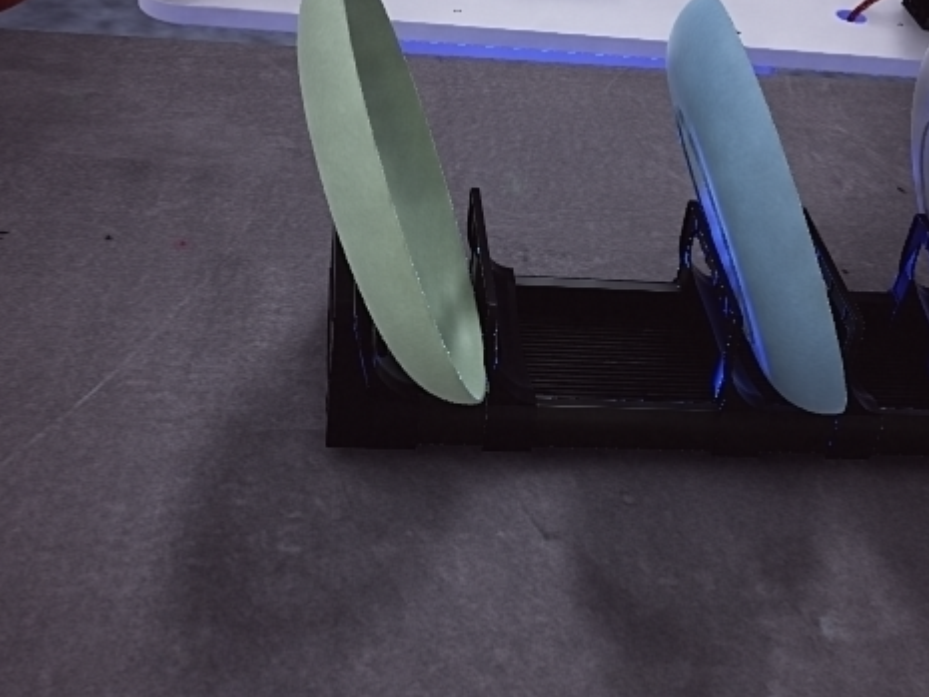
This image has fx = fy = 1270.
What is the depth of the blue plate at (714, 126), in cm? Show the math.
True size: about 18.0 cm
Opposite edges: (684, 8), (819, 413)
Size in pixels = sqrt((819 - 684)^2 + (413 - 8)^2) = 427 px
Distance from the camera = focal length * true size / size in pixels = 1270 * 18.0 / 427 = 53.5 cm
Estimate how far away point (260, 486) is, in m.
0.54
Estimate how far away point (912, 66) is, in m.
1.00
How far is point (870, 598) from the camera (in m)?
0.54
